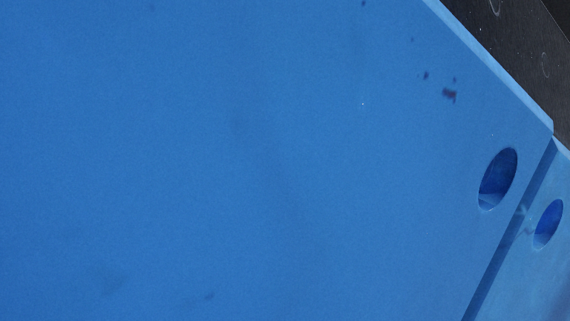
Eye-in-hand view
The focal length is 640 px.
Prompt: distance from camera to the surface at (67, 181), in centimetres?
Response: ~18.1 cm.

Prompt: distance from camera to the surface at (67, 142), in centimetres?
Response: ~17.6 cm.

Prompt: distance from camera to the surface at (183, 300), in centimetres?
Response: ~23.0 cm.

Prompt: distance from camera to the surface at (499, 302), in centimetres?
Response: ~44.5 cm.

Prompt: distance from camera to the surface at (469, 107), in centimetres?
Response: ~32.1 cm.

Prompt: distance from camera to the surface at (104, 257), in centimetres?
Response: ~19.9 cm.

